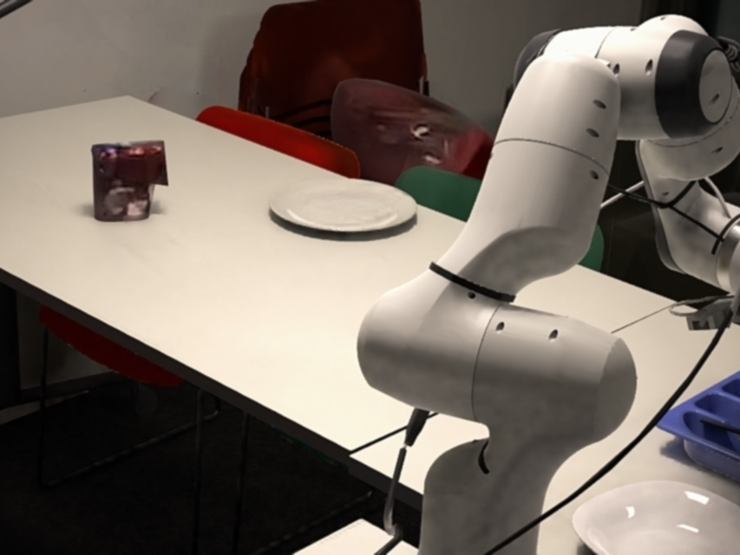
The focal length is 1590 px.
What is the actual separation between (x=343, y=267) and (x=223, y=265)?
196mm

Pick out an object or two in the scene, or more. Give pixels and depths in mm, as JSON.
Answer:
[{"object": "white round plate", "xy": [302, 205], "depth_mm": 2829}, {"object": "dark red package", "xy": [121, 180], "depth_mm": 2710}]

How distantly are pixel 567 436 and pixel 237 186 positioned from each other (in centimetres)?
164.1

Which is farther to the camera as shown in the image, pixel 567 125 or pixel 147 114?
pixel 147 114

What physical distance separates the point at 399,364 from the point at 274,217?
141.6 cm

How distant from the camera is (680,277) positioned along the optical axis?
3.711 meters

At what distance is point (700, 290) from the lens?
368.0cm

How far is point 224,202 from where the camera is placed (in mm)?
2846

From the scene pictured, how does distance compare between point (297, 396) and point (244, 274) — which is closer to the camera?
point (297, 396)

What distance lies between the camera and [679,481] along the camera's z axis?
1.998 meters

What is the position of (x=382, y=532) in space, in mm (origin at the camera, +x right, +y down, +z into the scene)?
(14, 293, 1817)

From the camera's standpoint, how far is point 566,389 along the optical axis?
134.5 cm

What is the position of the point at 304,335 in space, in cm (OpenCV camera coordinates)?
(-9.7, 8.5, 234.5)

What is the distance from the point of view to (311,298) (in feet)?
8.104

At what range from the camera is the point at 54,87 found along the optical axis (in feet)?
11.130

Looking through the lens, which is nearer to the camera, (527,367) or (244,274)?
(527,367)

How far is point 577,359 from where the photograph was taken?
4.422 ft

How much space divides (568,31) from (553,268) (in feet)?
0.902
